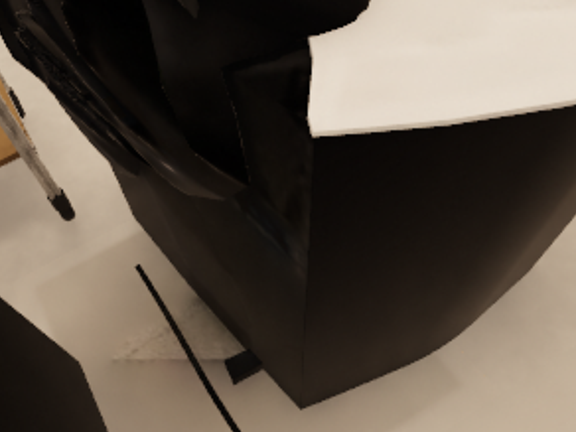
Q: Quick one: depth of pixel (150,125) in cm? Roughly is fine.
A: 28
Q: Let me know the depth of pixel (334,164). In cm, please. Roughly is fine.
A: 24
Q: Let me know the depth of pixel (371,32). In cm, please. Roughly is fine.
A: 24
